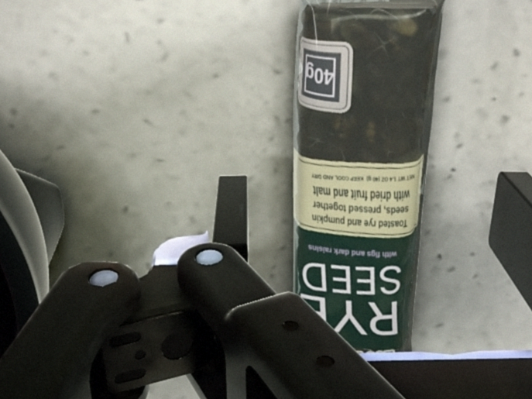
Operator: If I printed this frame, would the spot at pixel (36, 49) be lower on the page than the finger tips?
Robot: No
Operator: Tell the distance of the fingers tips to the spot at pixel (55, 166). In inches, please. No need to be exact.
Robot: Approx. 4 inches
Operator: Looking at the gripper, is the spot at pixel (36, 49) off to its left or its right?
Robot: Left
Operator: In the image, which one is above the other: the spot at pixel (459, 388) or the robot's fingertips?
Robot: The robot's fingertips
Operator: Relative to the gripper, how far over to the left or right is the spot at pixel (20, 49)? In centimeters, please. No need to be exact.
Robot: 10 centimeters to the left
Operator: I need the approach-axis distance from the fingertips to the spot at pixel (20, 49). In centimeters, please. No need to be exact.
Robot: Approx. 4 centimeters
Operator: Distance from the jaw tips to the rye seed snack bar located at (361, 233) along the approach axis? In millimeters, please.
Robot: Approx. 11 millimeters
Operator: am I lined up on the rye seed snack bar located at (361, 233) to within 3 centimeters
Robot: Yes
